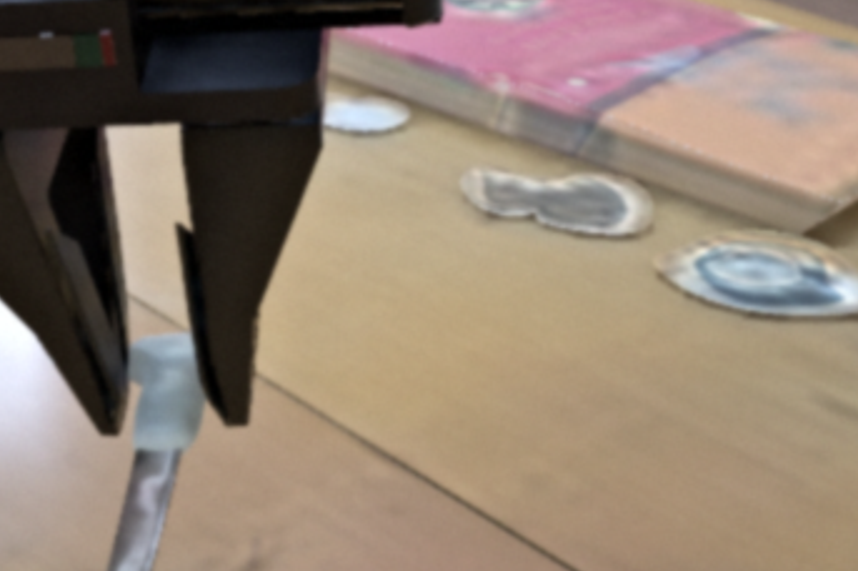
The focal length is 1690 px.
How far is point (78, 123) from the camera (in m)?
0.241
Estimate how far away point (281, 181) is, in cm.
24.9
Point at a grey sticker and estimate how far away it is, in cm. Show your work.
Position in the image: (596, 194)
Opposite edges: (465, 194), (652, 206)
Size in the image = √((652 - 465)² + (206 - 194)²) = 187 px
True size ≈ 6.5 cm
Depth = focal length · true size / size in the image = 1690 · 6.5 / 187 = 58.7 cm
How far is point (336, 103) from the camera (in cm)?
65.6
